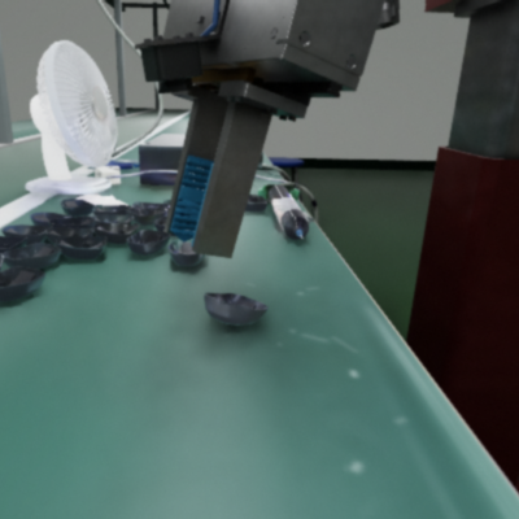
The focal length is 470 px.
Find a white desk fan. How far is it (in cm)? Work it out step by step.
Position in the image: (88, 109)
Endpoints: (70, 194), (77, 45)
Size in pixels = √((77 − 70)² + (194 − 45)²) = 149 px
Real size ≈ 20.4 cm
Distance = focal length × real size ÷ size in pixels = 470 × 20.4 ÷ 149 = 64.3 cm
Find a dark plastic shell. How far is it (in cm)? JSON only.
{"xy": [235, 310], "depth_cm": 28.9}
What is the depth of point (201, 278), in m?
0.390
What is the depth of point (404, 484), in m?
0.187
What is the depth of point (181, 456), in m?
0.199
